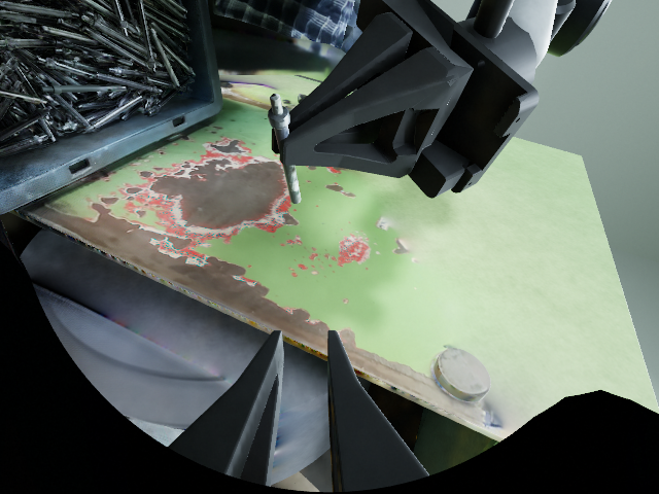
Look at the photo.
How far apart are point (485, 132) and point (295, 178) in real space, point to point in cm? Digits only. 9.8
From where this photo was taken, how far away is point (485, 132) in cm? Digits only. 18.5
Is point (230, 177) farther from the camera than point (482, 271)? Yes
What is the depth value of point (295, 178) in cm? Digits only. 18.8
